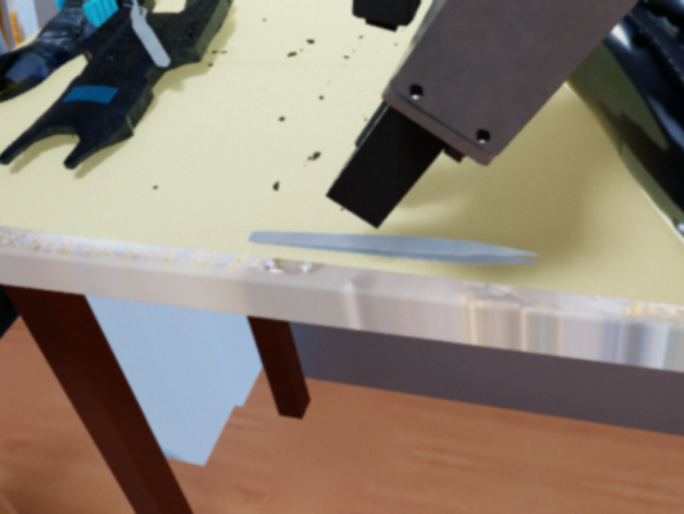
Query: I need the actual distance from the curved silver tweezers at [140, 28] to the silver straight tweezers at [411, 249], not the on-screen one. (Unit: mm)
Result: 318 millimeters
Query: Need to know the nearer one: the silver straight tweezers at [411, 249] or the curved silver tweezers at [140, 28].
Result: the silver straight tweezers
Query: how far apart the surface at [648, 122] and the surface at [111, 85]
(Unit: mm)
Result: 358 millimeters
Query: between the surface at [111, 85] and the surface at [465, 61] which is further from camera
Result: the surface at [111, 85]
